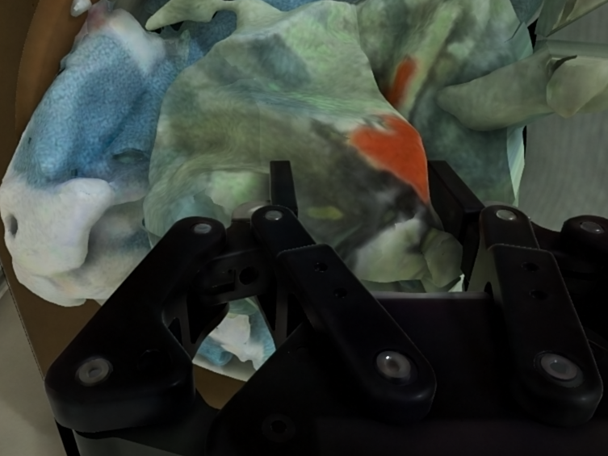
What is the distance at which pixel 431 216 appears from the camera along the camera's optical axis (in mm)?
148

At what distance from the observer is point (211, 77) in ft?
0.615

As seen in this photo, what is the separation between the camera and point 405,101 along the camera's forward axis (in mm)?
185

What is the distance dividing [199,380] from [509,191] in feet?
1.269

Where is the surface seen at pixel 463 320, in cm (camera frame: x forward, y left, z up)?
(9.6, -3.0, -1.8)

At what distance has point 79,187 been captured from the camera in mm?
212

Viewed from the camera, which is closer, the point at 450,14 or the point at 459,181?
the point at 459,181

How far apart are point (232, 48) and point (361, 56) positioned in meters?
0.052

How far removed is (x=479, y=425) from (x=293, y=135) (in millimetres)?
116

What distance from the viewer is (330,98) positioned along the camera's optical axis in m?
0.178

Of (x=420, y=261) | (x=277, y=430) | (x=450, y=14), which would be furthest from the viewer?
(x=450, y=14)

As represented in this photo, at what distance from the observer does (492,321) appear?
9.6 centimetres

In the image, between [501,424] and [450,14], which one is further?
[450,14]

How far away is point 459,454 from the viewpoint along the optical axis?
7.1 cm

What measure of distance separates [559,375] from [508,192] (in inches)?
4.24

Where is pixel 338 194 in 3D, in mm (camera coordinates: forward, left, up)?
(155, -11, 12)

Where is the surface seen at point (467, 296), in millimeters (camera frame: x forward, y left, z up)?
(103, -34, -14)

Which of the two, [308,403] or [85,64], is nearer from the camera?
[308,403]

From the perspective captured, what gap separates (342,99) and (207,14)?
0.241 feet

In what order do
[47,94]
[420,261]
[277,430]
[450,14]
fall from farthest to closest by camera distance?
[47,94]
[450,14]
[420,261]
[277,430]

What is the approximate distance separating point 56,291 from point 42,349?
26.5 centimetres

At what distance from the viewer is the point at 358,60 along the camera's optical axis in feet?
0.615

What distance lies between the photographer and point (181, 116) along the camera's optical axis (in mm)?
204
